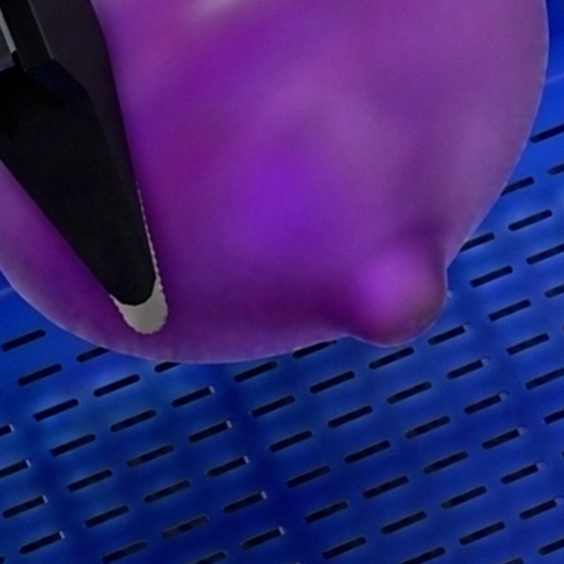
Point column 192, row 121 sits 15.7 inches from the camera.
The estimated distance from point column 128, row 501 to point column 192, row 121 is 7.4 inches.
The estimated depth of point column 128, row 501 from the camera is 22.7 inches.
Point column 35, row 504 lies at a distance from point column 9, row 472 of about 0.3 inches.
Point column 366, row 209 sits 16.1 inches from the camera.
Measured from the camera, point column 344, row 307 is 16.3 inches away.
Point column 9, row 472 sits 23.1 inches from the camera.
